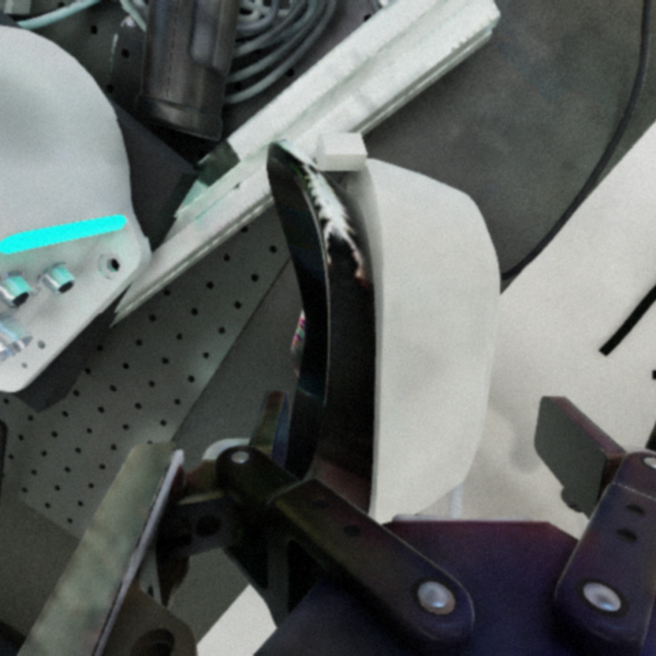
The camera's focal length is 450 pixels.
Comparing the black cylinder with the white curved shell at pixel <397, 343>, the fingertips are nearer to the white curved shell.
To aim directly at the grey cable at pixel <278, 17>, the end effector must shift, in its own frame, up.
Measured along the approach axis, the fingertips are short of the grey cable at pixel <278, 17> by 6.0 inches.
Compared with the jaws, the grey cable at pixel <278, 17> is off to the left.
